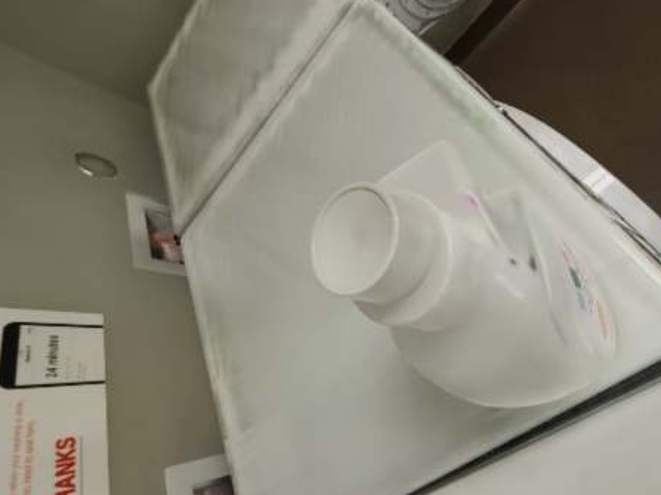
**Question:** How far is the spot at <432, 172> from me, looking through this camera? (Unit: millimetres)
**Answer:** Around 194 mm

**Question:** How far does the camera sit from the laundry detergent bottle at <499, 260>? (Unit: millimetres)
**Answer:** Around 155 mm

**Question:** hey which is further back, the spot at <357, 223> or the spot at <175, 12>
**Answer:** The spot at <175, 12>

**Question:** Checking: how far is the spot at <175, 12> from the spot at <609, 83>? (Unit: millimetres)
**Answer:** Around 1589 mm

